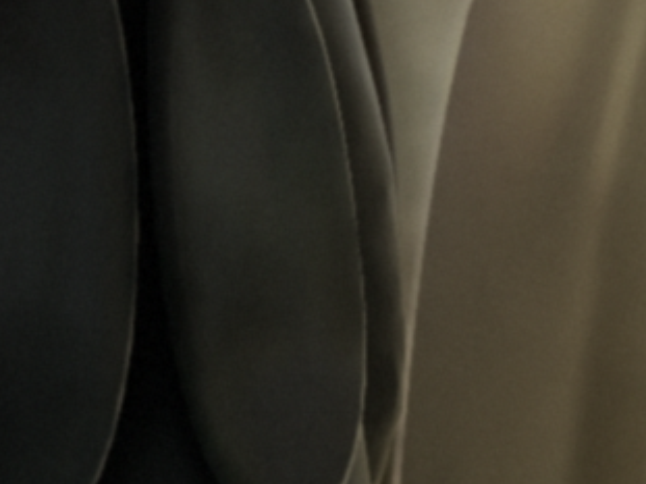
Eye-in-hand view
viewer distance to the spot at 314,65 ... 48 millimetres
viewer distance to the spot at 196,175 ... 45 millimetres
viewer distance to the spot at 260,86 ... 46 millimetres
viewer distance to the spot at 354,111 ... 118 millimetres
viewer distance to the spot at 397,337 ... 123 millimetres
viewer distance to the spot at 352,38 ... 123 millimetres
